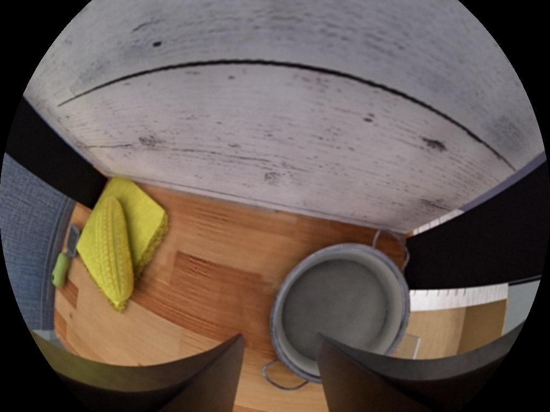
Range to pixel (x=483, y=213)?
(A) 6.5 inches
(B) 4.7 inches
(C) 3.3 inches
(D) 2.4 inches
D
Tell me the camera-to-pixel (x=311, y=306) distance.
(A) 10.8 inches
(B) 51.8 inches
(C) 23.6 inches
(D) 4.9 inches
D
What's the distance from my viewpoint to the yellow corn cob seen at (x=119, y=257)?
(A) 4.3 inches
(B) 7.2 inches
A
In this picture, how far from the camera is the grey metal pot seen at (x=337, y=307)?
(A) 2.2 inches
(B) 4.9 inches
B
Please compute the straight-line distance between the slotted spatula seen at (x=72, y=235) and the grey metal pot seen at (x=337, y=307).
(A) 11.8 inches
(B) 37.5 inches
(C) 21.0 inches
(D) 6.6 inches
A
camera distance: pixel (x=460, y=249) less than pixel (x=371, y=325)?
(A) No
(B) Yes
B
